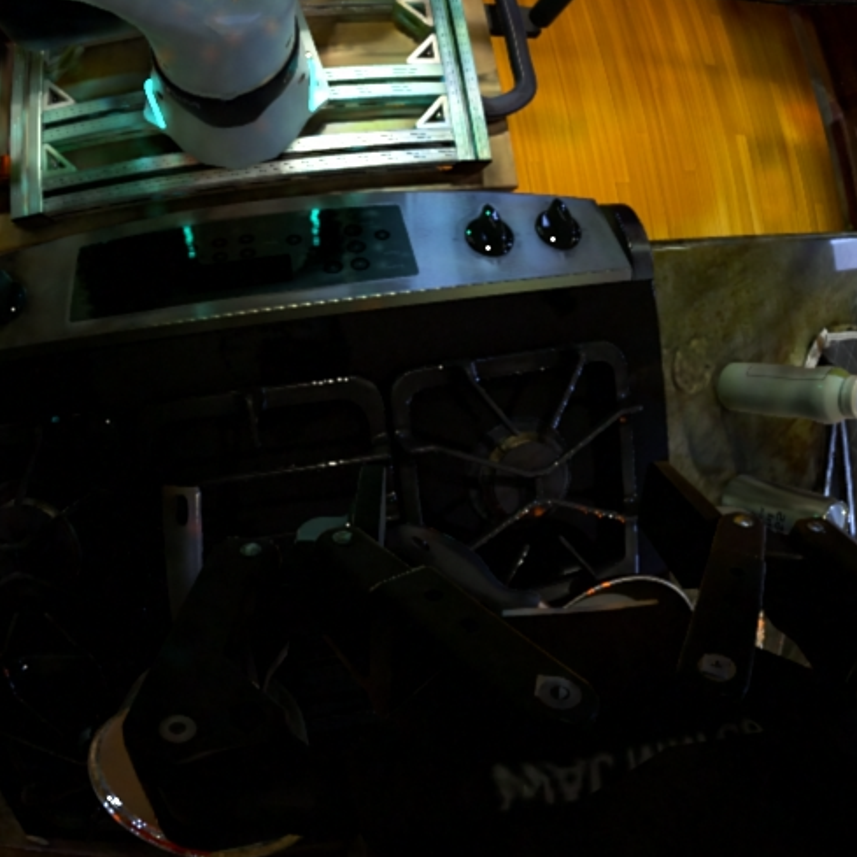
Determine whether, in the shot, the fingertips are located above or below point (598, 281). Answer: Below.
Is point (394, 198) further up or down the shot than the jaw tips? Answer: Up.
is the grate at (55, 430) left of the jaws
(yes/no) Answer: Yes.
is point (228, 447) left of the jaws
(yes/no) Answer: Yes.
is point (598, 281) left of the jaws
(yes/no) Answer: No.
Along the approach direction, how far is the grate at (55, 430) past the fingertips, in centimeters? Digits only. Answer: 21.9
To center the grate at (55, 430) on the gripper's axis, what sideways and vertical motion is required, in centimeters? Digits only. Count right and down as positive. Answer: (-31.3, 7.8)
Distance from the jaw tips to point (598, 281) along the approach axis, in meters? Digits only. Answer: 0.376
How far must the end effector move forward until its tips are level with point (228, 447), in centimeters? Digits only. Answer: 27.7
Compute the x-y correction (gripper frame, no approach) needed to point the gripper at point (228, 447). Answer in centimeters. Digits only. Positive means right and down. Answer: (-18.0, 10.9)
